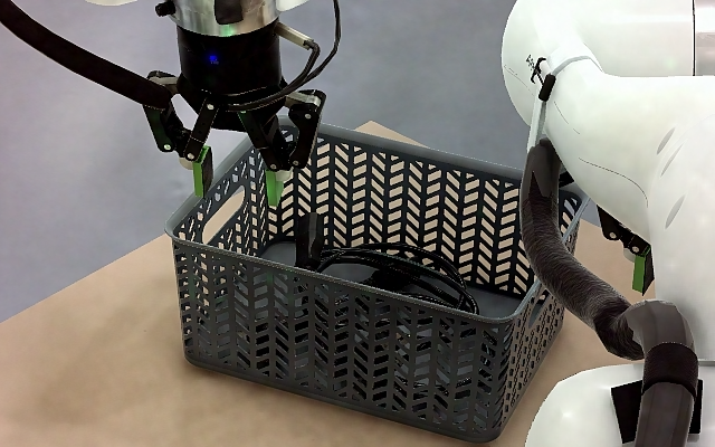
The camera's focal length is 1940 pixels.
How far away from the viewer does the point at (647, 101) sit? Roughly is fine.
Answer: ~1.0 m
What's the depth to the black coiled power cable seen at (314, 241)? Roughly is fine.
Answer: ~1.7 m
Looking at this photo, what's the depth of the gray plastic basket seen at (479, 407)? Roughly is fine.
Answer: ~1.6 m
